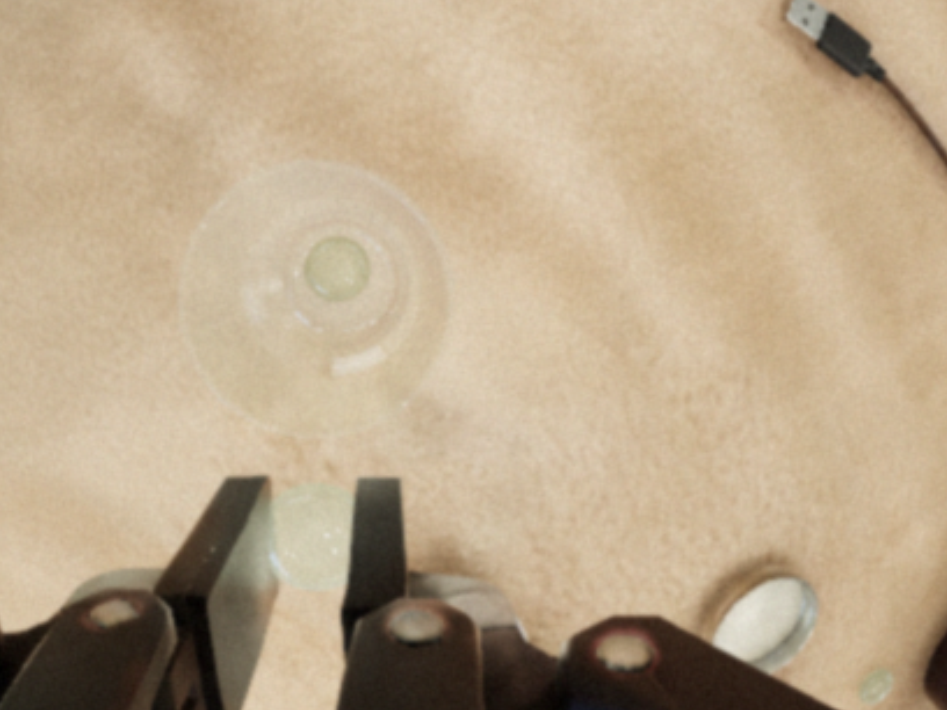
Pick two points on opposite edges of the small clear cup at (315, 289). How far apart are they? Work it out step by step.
True size: about 5.1 cm
Opposite edges: (315, 160), (315, 438)
Apparent size = 438 - 160 = 278 px
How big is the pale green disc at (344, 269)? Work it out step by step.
True size: about 1.6 cm
Opposite edges: (304, 269), (370, 269)
Apparent size = 370 - 304 = 66 px
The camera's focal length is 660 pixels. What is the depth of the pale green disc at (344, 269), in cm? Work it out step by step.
Depth = focal length * true size / apparent size = 660 * 1.6 / 66 = 16.0 cm
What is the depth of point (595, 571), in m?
0.19
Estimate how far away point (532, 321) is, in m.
0.18
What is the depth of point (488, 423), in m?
0.18
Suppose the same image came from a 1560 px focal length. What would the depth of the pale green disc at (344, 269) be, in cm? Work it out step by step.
Depth = focal length * true size / apparent size = 1560 * 1.6 / 66 = 37.8 cm
